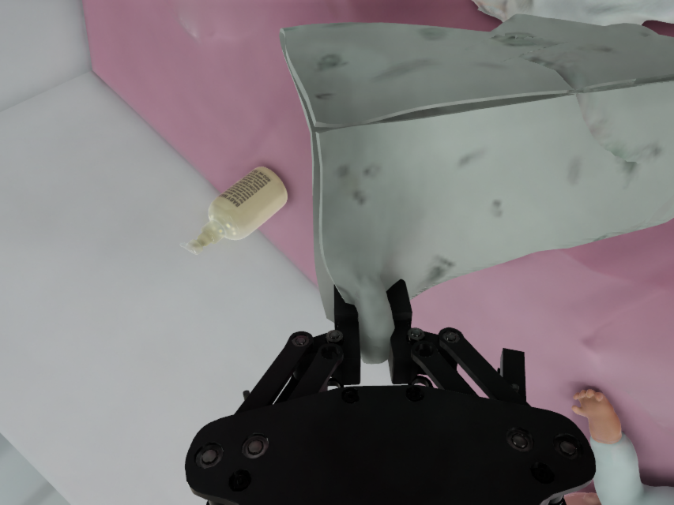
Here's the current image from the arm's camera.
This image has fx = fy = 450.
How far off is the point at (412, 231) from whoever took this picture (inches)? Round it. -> 6
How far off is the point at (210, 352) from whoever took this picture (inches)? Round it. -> 30
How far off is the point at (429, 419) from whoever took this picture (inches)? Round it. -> 4
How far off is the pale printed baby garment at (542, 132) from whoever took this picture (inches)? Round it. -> 6
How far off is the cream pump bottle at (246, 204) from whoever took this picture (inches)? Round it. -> 26
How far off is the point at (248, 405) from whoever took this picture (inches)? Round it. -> 5
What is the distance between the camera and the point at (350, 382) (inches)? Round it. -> 5
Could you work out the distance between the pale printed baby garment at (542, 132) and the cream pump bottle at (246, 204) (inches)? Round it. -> 21
